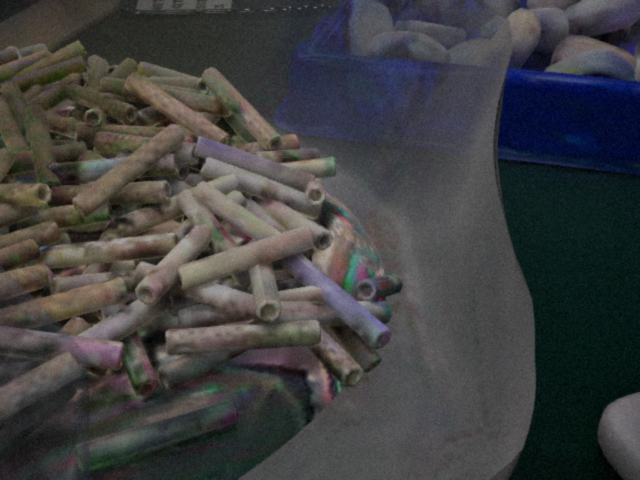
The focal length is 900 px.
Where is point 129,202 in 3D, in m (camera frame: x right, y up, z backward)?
(-0.047, 0.009, -0.224)

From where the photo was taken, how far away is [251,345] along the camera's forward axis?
0.192m

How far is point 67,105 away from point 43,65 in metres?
0.015

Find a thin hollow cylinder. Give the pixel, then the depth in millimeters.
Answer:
(253, 163), 234 millimeters

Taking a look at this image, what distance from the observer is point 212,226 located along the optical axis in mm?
215

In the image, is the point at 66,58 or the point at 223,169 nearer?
the point at 223,169

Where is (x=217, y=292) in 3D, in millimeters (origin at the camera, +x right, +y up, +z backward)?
(-23, -12, -197)

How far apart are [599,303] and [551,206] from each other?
0.049 m

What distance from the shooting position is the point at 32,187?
8.20 inches

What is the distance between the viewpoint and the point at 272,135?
25.0 centimetres

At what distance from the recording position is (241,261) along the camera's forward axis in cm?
20.0

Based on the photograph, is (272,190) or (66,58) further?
(66,58)

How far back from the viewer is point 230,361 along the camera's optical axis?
0.648 ft

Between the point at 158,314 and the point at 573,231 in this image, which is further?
the point at 573,231

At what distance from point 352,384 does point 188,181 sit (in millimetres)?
76

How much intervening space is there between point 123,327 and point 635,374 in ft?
0.404

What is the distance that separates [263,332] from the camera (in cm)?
19.2

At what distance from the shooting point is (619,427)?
19.0cm
